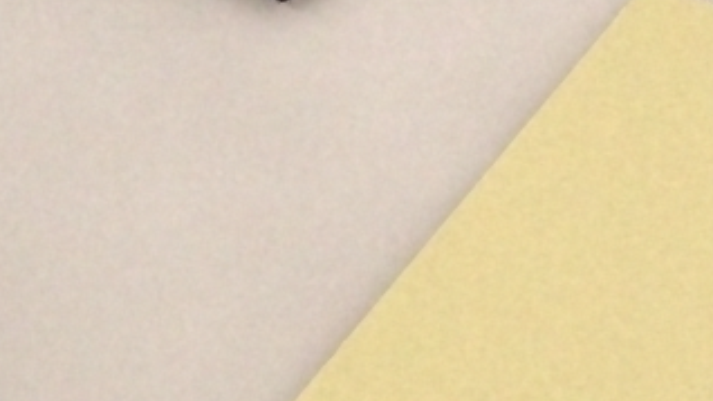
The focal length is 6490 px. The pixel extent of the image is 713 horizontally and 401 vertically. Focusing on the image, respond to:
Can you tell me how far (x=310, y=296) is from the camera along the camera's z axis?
76.77 inches

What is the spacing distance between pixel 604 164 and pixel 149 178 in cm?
14.0

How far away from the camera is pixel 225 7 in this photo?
2.049m

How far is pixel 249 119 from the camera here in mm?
2010

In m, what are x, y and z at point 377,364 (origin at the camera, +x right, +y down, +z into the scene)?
(0.006, 0.048, 1.917)

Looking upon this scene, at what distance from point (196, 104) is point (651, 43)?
0.468 feet

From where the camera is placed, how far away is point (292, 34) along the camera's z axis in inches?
80.25

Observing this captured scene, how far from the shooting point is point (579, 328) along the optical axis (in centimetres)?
192.4

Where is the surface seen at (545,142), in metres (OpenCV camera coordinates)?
(0.058, -0.018, 1.985)

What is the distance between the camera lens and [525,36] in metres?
2.033

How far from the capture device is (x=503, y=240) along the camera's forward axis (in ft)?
6.409

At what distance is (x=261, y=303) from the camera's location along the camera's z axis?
1.949m

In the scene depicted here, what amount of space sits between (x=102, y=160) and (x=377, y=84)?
0.297ft

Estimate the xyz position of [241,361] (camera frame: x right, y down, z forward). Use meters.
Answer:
(-0.034, 0.048, 1.931)

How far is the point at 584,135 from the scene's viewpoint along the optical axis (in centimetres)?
198.7
